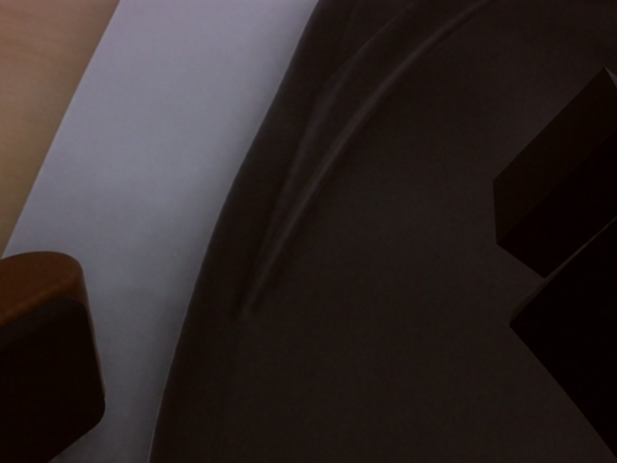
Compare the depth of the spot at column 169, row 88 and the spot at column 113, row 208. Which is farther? spot at column 169, row 88
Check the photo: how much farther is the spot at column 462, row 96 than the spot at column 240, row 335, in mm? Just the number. 59
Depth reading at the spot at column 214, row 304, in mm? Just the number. 118
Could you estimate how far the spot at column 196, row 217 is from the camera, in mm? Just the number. 155
